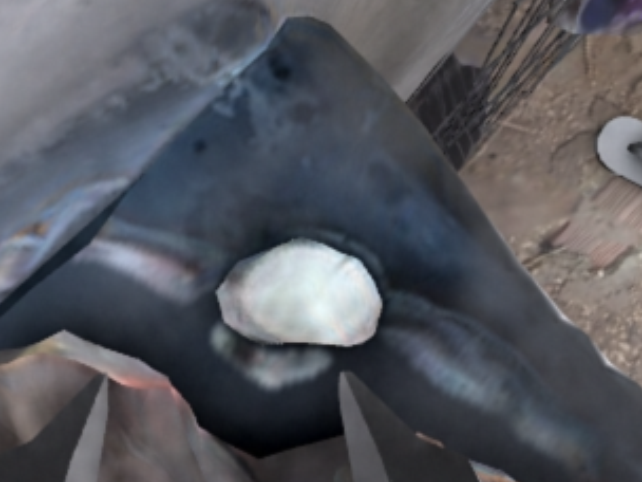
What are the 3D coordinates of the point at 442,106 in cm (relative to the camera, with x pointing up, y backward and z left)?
(16.6, -89.7, -14.6)

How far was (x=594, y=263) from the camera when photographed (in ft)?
3.69

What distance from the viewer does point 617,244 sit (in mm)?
1132

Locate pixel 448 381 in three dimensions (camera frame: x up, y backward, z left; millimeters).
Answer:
(-32, -163, -28)

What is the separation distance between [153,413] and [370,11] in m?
0.17

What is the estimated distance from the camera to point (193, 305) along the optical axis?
159mm

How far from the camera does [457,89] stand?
90.1cm

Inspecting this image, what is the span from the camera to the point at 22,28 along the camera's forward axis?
9.9 cm

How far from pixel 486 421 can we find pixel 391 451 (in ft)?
0.22

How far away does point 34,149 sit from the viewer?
0.447 ft

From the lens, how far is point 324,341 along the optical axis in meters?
0.15

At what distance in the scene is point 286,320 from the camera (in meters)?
0.14
